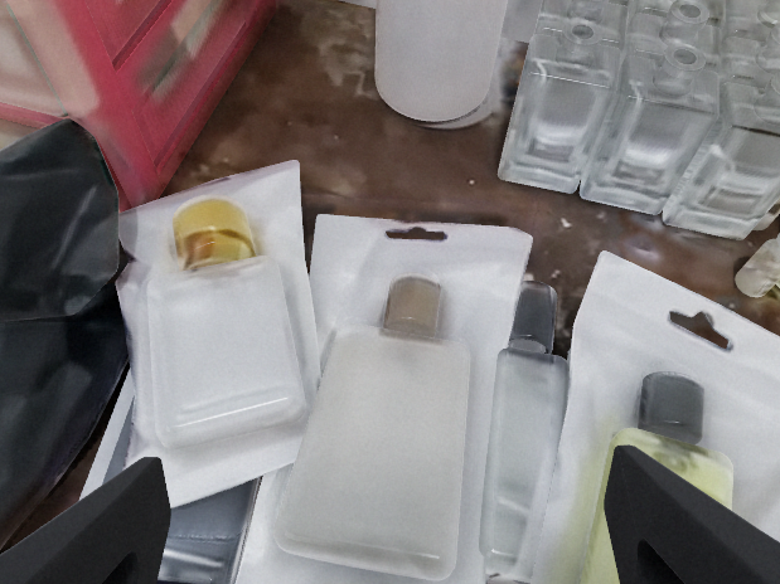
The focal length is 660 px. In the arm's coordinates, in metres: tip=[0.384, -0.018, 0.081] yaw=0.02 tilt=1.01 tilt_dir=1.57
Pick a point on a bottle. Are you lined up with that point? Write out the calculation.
Bottle: at (537, 387)
Where the gripper would land if lowered vertically: (380, 550)
Error right in the image: about 0.049 m
Error up in the image: about 0.051 m
Image right, in the arm's axes = (cos(yaw), sin(yaw)) = (cos(0.02), sin(0.02)) = (1.000, 0.020)
Image up, in the arm's axes = (-sin(yaw), cos(yaw)) = (-0.020, 1.000)
Move = error right * image right + error up * image up = 0.049 * (1.000, 0.020) + 0.051 * (-0.020, 1.000) = (0.048, 0.052) m
Goal = tip + move = (0.384, -0.018) + (0.048, 0.052) = (0.432, 0.034) m
Length of the move = sqrt(0.048^2 + 0.052^2) = 0.071 m
Lined up (within 0.02 m)? 0.071 >= 0.02, so no
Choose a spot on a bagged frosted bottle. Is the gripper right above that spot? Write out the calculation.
Bagged frosted bottle: at (371, 530)
Where the gripper would land if lowered vertically: (380, 550)
Error right in the image: about -0.003 m
Error up in the image: about 0.006 m
Image right, in the arm's axes = (cos(yaw), sin(yaw)) = (cos(0.02), sin(0.02)) = (1.000, 0.020)
Image up, in the arm's axes = (-sin(yaw), cos(yaw)) = (-0.020, 1.000)
Move = error right * image right + error up * image up = -0.003 * (1.000, 0.020) + 0.006 * (-0.020, 1.000) = (-0.003, 0.006) m
Goal = tip + move = (0.384, -0.018) + (-0.003, 0.006) = (0.381, -0.012) m
Length of the move = sqrt((-0.003)^2 + 0.006^2) = 0.007 m
Lined up (within 0.02 m)? 0.007 < 0.02, so yes
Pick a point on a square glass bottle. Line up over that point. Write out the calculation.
Square glass bottle: at (727, 176)
Where the gripper would land if lowered vertically: (380, 550)
Error right in the image: about 0.133 m
Error up in the image: about 0.137 m
Image right, in the arm's axes = (cos(yaw), sin(yaw)) = (cos(0.02), sin(0.02)) = (1.000, 0.020)
Image up, in the arm's axes = (-sin(yaw), cos(yaw)) = (-0.020, 1.000)
Move = error right * image right + error up * image up = 0.133 * (1.000, 0.020) + 0.137 * (-0.020, 1.000) = (0.130, 0.140) m
Goal = tip + move = (0.384, -0.018) + (0.130, 0.140) = (0.514, 0.122) m
Length of the move = sqrt(0.130^2 + 0.140^2) = 0.191 m
Lined up before moving (within 0.02 m)? 0.191 >= 0.02, so no
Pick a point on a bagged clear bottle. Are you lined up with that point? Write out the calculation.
Bagged clear bottle: at (223, 378)
Where the gripper would land if lowered vertically: (380, 550)
Error right in the image: about -0.048 m
Error up in the image: about 0.048 m
Image right, in the arm's axes = (cos(yaw), sin(yaw)) = (cos(0.02), sin(0.02)) = (1.000, 0.020)
Image up, in the arm's axes = (-sin(yaw), cos(yaw)) = (-0.020, 1.000)
Move = error right * image right + error up * image up = -0.048 * (1.000, 0.020) + 0.048 * (-0.020, 1.000) = (-0.049, 0.047) m
Goal = tip + move = (0.384, -0.018) + (-0.049, 0.047) = (0.335, 0.029) m
Length of the move = sqrt((-0.049)^2 + 0.047^2) = 0.068 m
Lined up (within 0.02 m)? 0.068 >= 0.02, so no
